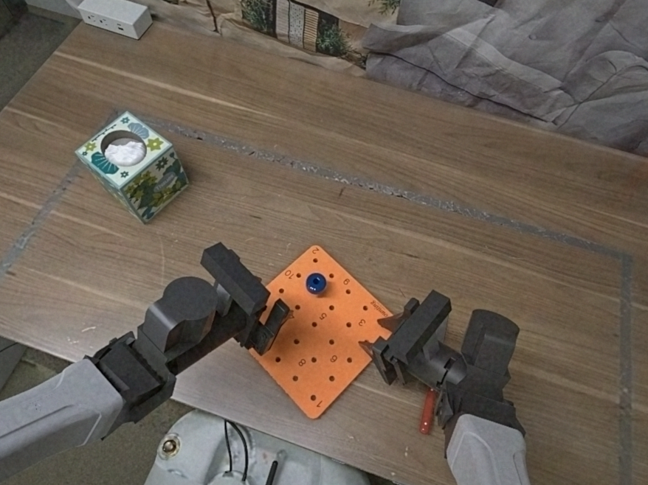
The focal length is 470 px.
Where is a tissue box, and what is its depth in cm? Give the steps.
Location: (136, 174)
Endpoints: (104, 128), (169, 202)
Span in the image = sqrt((169 - 104)^2 + (202 - 128)^2) = 98 px
Physical span ≈ 16.4 cm
Distance = focal length * physical span / span in the image = 470 * 16.4 / 98 = 78.7 cm
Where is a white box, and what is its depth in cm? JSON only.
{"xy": [114, 9], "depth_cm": 103.2}
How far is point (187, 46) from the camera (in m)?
1.053
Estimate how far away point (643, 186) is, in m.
0.933
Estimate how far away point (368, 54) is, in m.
0.962
